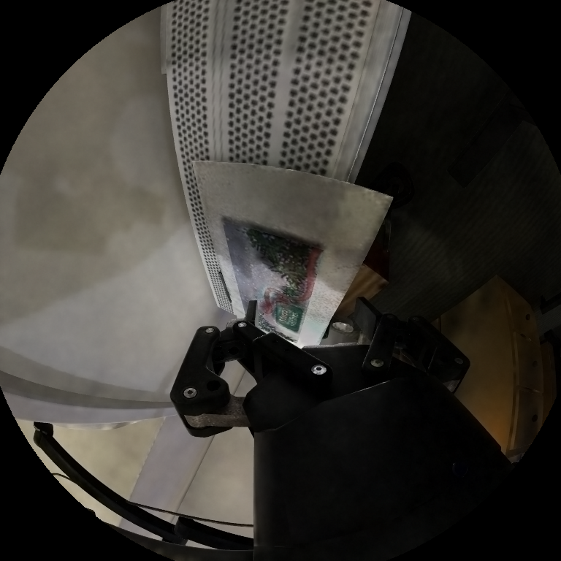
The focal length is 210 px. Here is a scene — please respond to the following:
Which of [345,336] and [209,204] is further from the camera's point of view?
[345,336]

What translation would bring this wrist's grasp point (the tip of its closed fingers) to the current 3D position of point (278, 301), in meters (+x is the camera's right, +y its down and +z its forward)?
(-0.024, 0.001, 0.034)

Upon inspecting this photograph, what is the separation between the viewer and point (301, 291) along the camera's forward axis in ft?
0.58

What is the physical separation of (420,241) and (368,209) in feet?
2.41

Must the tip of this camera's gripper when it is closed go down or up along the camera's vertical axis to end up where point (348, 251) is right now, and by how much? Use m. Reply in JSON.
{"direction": "up", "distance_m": 0.038}

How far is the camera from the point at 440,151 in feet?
1.23

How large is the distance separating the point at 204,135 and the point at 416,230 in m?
0.75

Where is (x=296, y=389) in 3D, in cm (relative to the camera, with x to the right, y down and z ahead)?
(0.6, 4.2, 7.2)

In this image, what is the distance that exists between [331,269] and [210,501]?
1628mm

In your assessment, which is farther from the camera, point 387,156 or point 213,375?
point 387,156

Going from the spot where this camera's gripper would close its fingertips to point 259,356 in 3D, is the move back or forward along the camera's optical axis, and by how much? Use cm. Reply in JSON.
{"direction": "back", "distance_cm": 8.0}

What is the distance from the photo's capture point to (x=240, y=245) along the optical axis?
0.16 meters

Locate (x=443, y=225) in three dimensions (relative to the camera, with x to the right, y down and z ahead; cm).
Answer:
(56.6, -19.1, 54.2)

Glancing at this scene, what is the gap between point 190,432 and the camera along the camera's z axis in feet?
0.21

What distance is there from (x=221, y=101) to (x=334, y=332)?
1.55 m

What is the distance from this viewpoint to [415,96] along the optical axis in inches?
11.58

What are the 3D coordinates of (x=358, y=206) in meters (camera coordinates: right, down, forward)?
(0.040, -0.038, 0.095)

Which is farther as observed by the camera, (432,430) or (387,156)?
(387,156)

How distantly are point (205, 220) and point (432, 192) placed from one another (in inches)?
26.31

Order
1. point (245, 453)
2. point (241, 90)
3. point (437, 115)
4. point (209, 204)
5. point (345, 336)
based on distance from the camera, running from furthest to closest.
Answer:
point (345, 336)
point (245, 453)
point (437, 115)
point (209, 204)
point (241, 90)

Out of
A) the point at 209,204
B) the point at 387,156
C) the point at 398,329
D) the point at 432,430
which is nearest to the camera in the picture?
the point at 432,430

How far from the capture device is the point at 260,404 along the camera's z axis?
6.5 centimetres

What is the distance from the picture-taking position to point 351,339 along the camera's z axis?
4.810 feet

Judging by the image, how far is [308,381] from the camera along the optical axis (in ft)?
0.23

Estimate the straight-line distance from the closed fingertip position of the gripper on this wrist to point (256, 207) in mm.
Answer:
92

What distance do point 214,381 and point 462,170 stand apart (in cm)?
62.9

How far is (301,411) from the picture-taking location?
0.06 metres
